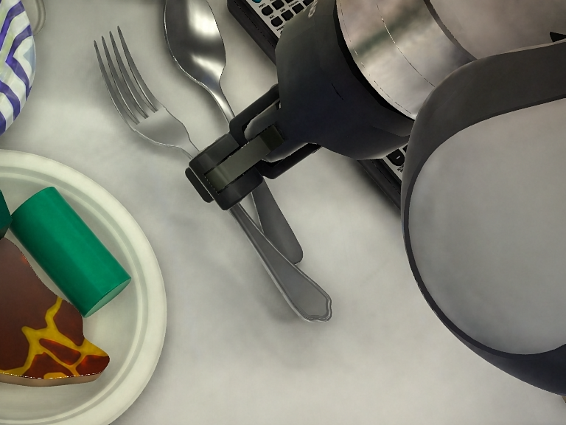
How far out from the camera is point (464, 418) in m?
0.65

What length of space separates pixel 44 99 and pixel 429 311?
0.25m

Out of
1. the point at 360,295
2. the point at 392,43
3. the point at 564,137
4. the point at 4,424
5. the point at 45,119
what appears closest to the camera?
the point at 564,137

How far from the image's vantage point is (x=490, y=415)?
66.2cm

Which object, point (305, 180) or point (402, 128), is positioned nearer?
point (402, 128)

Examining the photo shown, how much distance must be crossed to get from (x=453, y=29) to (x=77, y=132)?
27.4 cm

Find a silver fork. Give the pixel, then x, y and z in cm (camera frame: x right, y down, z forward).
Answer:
[150, 128], at (-7.0, -4.4, 61.8)

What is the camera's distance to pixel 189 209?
0.64 meters

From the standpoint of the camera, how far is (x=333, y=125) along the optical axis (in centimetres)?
48.5

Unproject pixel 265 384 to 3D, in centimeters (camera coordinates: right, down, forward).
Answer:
(-0.9, 8.9, 60.7)

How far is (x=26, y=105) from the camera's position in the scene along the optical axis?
61.9cm

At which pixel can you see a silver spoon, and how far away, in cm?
[200, 43], 68.5 cm

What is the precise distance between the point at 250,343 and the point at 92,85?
166 mm

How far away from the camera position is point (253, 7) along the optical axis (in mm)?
692

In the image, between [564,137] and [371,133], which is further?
[371,133]

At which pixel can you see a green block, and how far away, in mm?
(74,275), 559 mm

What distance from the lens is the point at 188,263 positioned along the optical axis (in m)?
0.62

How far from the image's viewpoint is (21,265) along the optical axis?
0.56 metres

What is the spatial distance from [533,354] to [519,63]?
0.08m

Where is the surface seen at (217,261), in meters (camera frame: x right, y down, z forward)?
(-0.035, 0.026, 0.628)
